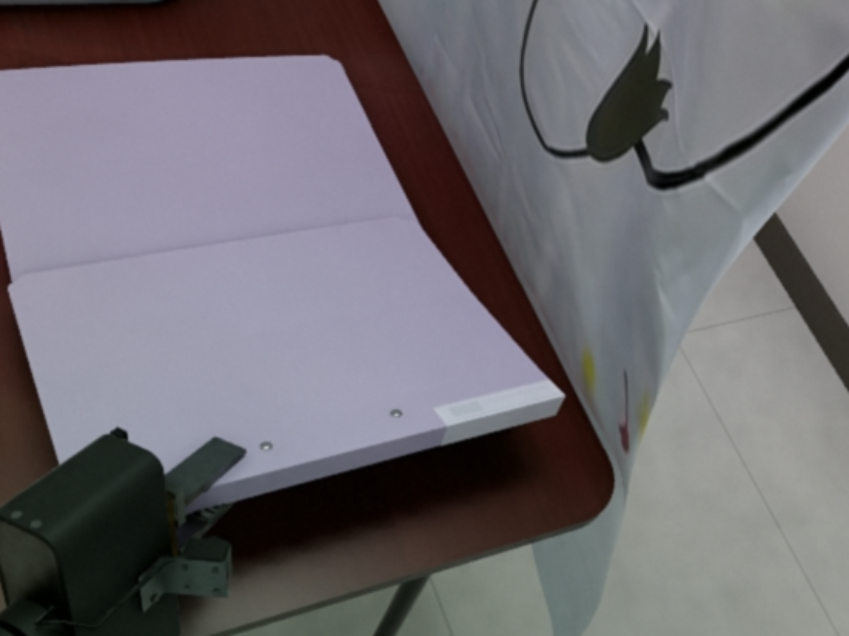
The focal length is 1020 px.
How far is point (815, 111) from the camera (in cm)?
51.3
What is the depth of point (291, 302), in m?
0.749
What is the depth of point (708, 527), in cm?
166.6
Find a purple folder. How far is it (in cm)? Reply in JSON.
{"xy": [259, 321], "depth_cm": 72.7}
